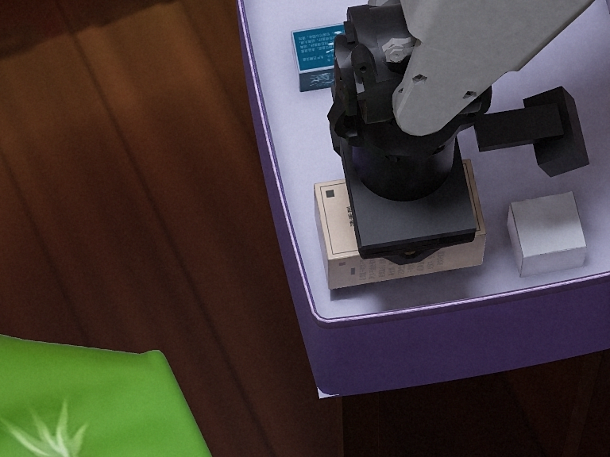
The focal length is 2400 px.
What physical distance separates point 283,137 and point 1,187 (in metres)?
0.586

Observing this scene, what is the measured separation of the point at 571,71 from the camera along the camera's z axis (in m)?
1.543

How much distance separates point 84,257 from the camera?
2.033 m

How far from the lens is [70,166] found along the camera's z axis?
2067 millimetres

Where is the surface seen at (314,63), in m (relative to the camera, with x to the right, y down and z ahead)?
(0.006, -0.104, 1.519)

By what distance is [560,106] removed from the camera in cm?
135.9

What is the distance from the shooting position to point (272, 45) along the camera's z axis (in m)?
1.556

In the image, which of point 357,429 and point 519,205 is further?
point 357,429

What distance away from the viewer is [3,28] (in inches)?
83.54

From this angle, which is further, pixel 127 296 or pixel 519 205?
pixel 127 296

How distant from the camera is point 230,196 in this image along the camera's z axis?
6.732ft

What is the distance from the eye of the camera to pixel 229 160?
2.065 metres

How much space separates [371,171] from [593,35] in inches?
11.22

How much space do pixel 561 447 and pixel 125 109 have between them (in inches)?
18.84

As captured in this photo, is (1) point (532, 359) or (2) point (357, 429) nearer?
(1) point (532, 359)

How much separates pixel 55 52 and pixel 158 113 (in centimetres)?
11.0

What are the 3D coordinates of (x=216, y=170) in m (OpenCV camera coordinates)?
(-0.076, -0.050, 2.062)
